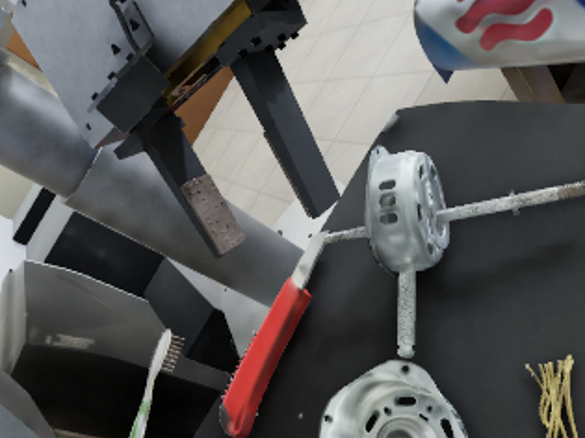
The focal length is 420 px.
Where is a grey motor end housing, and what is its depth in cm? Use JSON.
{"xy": [420, 437], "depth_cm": 24.1}
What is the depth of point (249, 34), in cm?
16.4
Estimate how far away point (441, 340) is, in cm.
26.8
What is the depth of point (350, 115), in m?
1.67
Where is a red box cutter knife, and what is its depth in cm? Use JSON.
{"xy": [236, 412], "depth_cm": 35.6}
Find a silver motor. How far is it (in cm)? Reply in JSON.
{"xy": [400, 234], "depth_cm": 24.8}
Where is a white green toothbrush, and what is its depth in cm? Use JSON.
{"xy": [140, 427], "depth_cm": 32.1}
